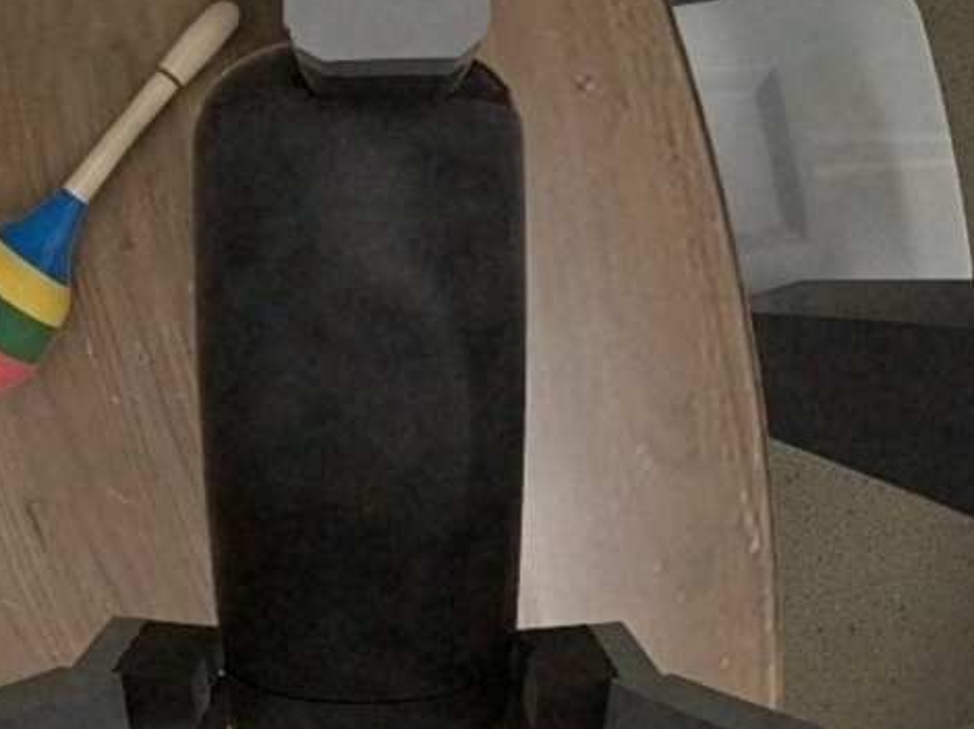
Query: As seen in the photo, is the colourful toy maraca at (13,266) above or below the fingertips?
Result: above
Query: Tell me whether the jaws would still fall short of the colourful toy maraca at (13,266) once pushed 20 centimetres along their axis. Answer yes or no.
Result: no
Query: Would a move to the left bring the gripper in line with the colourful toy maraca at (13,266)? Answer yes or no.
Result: yes
